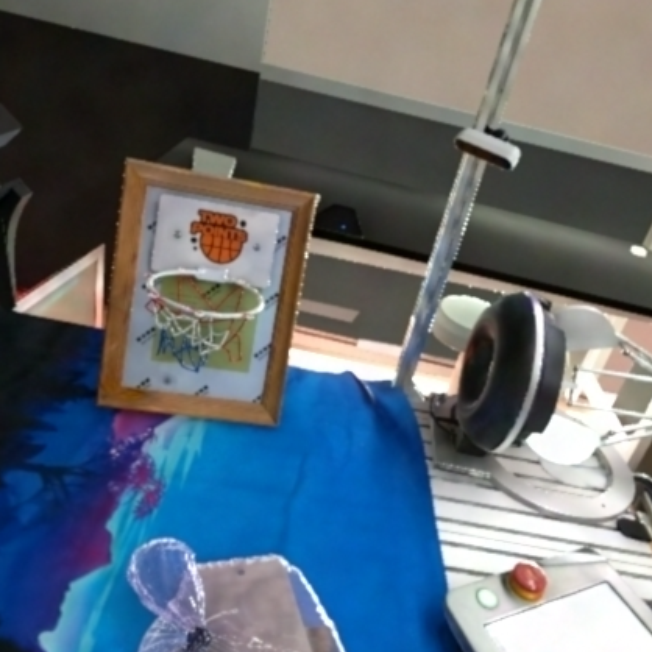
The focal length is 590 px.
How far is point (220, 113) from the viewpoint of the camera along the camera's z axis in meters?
2.081

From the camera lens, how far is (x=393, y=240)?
1674 millimetres

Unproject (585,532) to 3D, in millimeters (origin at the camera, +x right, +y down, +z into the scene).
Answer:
(373, 296, 840)

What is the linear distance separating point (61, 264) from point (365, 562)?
6.779ft

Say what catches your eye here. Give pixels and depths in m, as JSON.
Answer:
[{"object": "basketball hoop", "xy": [198, 295], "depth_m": 0.857}]

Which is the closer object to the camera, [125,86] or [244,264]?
[244,264]

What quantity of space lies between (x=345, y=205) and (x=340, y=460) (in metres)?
1.146

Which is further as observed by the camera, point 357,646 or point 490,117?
point 490,117

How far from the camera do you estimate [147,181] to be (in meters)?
0.818

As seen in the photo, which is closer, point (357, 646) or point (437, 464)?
point (357, 646)

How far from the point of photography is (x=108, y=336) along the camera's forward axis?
84.6 cm

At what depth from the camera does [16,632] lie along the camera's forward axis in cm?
58.3

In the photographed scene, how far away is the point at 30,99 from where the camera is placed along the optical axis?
2098 mm

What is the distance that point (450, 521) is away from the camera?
2.693 feet

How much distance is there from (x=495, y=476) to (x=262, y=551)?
0.378 metres

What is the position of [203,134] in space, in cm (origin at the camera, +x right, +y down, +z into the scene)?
(-43.1, -67.9, 212.1)

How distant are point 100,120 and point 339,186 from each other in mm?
876

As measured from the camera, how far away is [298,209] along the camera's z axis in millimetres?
845
